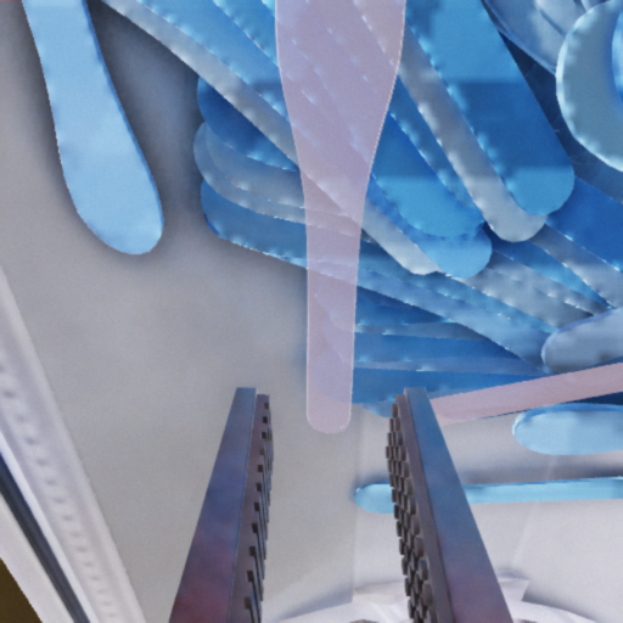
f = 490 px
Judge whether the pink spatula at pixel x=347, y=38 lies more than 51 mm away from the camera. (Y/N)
Y.
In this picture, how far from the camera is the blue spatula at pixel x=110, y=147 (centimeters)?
~10.4 cm.
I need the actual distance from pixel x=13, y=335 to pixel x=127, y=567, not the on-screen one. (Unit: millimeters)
~114 mm.
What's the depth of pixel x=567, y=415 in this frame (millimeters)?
~146 mm.
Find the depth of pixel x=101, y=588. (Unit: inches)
~8.0 in.
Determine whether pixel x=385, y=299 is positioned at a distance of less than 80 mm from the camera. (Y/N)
N.
